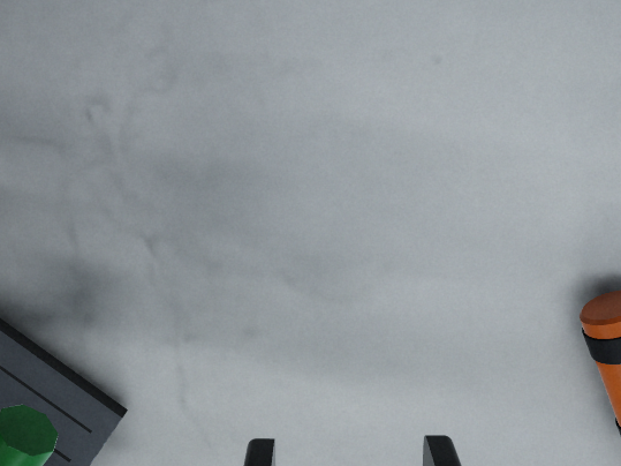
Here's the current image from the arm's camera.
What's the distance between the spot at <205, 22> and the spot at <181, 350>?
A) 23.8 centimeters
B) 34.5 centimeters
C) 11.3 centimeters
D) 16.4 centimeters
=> C
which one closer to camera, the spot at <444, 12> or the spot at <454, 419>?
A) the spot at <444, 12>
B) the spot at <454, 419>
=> A
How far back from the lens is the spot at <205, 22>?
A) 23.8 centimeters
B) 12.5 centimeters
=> A
